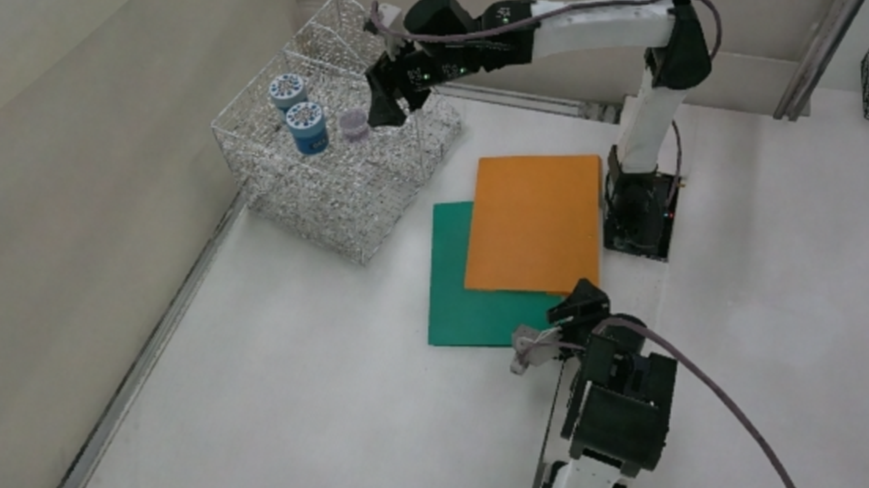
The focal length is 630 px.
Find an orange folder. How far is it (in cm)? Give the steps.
Pixel: (520, 233)
Edge pixels: (471, 226), (602, 224)
Span in pixels = sqrt((602 - 471)**2 + (226 - 224)**2) = 131 px
Real span ~ 24.2 cm
Distance from the camera = focal length * real span / span in pixels = 630 * 24.2 / 131 = 116.4 cm
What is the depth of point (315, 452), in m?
1.045
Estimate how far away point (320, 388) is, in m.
1.105
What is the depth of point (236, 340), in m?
1.180
